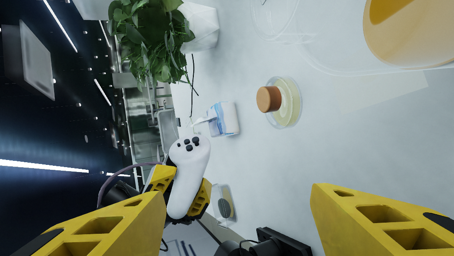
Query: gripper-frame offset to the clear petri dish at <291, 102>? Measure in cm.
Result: The TCP reaches the clear petri dish at <291, 102> after a tool-frame translation of 10.9 centimeters to the right, 7.1 centimeters down and 27.6 centimeters forward.
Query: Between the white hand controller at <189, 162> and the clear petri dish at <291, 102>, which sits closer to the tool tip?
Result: That would be the white hand controller.
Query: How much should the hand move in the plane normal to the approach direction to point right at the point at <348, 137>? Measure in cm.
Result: To line the gripper up with the point at <348, 137> in its own frame, it should move 16.6 centimeters to the right and 8.7 centimeters down.
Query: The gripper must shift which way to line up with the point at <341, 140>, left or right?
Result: Hmm, right.
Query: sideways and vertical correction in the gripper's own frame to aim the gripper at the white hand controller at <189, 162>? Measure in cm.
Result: The gripper should go 5.8 centimeters to the left and 12.6 centimeters down.
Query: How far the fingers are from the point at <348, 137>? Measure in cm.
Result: Looks like 26.6 centimeters.
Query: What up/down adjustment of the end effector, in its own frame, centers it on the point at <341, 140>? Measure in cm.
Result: The up/down offset of the point at <341, 140> from the tool axis, in the gripper frame, is 9.7 centimeters down.
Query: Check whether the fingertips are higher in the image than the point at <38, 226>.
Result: Yes.
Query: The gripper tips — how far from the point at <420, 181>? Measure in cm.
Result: My estimate: 24.1 centimeters.
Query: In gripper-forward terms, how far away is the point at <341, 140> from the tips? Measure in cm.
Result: The point at <341, 140> is 19.7 centimeters ahead.
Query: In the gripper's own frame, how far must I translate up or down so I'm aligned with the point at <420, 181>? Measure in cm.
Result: The TCP, moving up or down in the gripper frame to center on the point at <420, 181>, needs to go 8.7 centimeters down.
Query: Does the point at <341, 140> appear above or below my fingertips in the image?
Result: The point at <341, 140> appears above the fingertips in the image.
